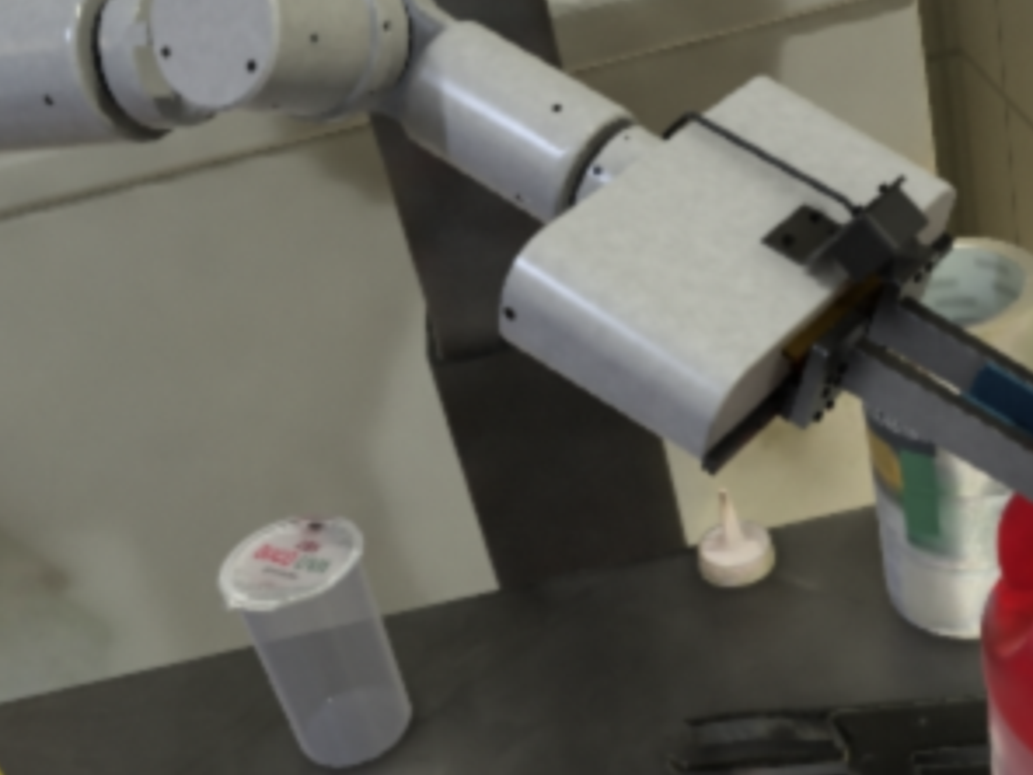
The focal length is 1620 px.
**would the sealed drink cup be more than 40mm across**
Yes.

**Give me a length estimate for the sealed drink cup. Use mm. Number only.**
130

